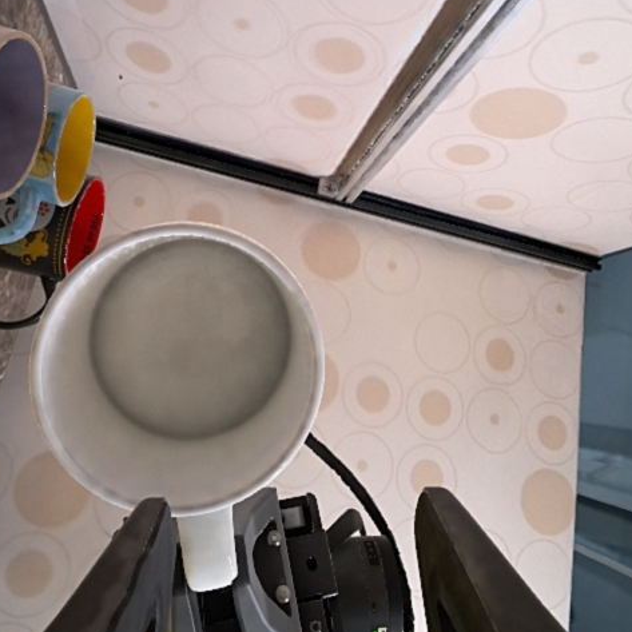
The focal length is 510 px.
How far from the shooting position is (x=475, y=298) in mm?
943

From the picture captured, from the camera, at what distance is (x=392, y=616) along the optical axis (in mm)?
311

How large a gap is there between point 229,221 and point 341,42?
0.387 meters

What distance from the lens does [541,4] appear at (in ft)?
1.436

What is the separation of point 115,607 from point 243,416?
0.157m

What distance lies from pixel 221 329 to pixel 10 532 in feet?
2.301

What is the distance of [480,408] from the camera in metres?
0.918

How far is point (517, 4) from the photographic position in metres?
0.397

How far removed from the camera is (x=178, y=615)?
0.172 m

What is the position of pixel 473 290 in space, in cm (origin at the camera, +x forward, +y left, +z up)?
(94.5, -28.2, 5.2)

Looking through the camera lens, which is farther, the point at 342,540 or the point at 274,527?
the point at 342,540

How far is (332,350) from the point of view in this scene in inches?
34.00

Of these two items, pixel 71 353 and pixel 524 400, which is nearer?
pixel 71 353

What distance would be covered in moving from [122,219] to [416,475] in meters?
0.634

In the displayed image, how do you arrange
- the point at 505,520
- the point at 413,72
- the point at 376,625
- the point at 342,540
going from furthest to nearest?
the point at 505,520, the point at 413,72, the point at 342,540, the point at 376,625

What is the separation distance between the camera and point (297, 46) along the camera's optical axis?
0.546 metres

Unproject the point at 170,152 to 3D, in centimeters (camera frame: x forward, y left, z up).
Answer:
(79.8, 24.0, 26.9)

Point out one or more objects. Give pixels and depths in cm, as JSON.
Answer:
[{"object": "large white mug", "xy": [169, 337], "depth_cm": 21.7}]
